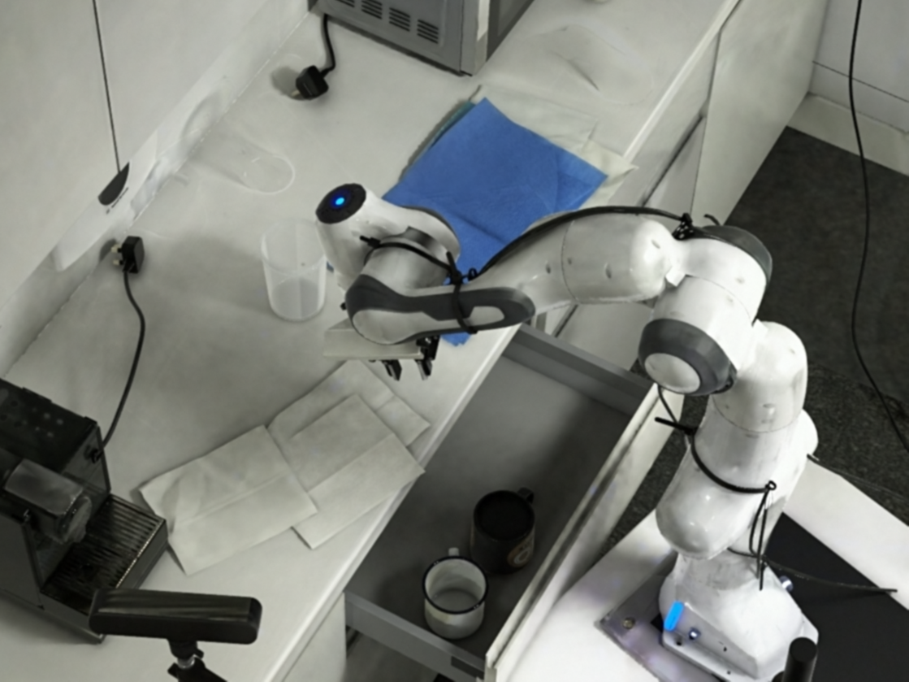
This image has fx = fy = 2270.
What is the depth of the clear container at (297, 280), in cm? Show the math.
Real size: about 15.3 cm
Opposite edges: (284, 218), (306, 319)
Apparent size = sqrt((306 - 284)^2 + (319 - 218)^2) = 103 px
Distance = focal length * real size / apparent size = 2270 * 15.3 / 103 = 337.2 cm
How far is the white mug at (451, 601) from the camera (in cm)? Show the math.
Real size: about 11.6 cm
Opposite edges: (444, 636), (461, 556)
Apparent size = sqrt((461 - 444)^2 + (636 - 556)^2) = 82 px
Distance = focal length * real size / apparent size = 2270 * 11.6 / 82 = 321.1 cm
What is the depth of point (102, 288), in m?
3.31
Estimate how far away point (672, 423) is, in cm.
282.2
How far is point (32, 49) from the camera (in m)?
2.31
